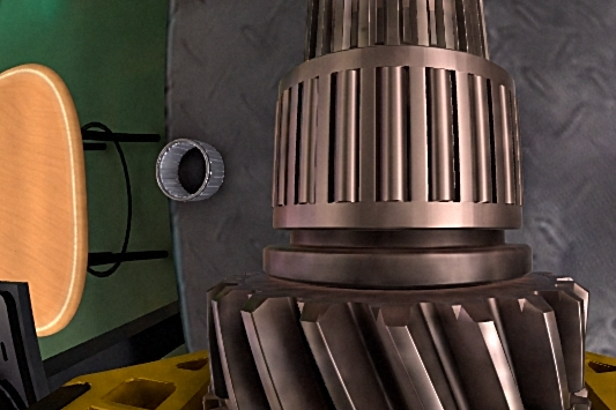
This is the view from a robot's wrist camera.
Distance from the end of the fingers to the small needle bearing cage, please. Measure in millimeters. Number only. 177
